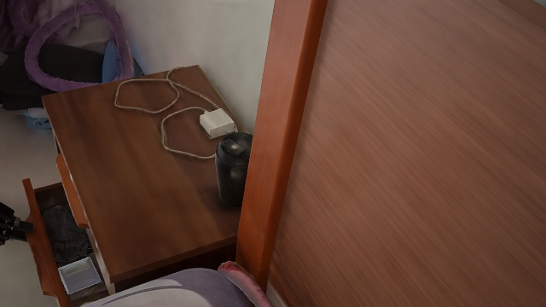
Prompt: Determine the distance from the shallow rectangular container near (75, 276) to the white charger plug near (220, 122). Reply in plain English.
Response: Approximately 0.48 metres.

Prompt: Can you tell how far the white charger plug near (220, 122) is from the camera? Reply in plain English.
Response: The depth is 1.26 metres.

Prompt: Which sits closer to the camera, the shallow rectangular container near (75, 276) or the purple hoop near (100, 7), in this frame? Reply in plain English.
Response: The shallow rectangular container.

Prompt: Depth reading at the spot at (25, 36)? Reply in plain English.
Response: That's 2.00 metres.

